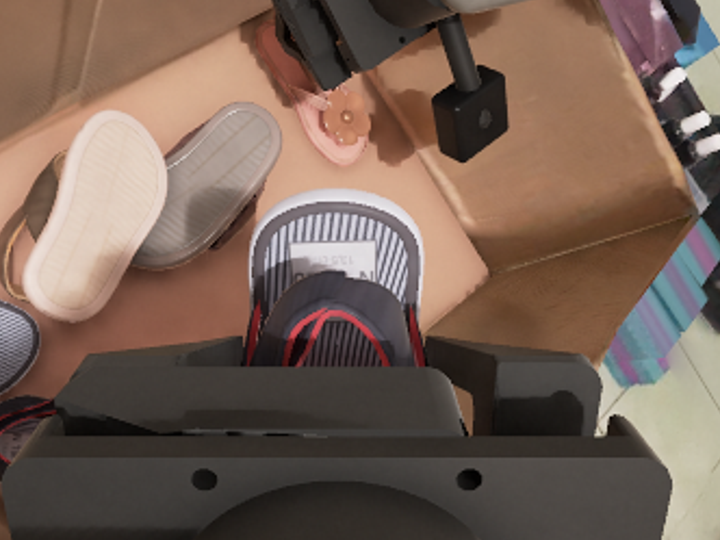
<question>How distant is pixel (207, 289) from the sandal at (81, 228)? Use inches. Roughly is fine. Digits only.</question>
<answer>4</answer>
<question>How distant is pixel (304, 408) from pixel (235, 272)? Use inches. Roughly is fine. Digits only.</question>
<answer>16</answer>
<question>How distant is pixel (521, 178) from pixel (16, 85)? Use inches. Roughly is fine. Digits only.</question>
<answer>14</answer>
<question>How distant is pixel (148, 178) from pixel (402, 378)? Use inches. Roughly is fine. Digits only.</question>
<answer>14</answer>
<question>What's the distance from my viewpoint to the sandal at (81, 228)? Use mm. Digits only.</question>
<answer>429</answer>
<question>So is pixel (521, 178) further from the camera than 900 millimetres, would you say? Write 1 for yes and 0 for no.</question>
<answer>0</answer>
